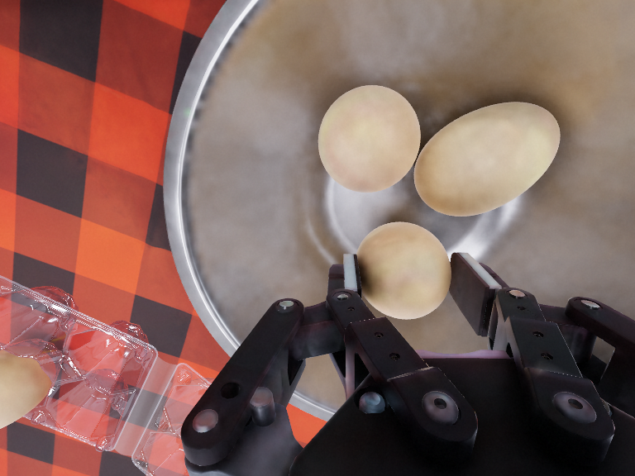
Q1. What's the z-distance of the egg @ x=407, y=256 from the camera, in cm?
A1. 14.2 cm

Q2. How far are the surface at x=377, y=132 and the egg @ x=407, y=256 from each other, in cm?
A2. 5.4 cm

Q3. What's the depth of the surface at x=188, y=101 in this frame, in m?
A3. 0.106 m

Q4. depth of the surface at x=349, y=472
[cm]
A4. 6.3 cm

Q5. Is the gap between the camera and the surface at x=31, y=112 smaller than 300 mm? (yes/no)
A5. yes

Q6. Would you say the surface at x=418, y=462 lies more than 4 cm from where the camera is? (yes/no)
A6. yes

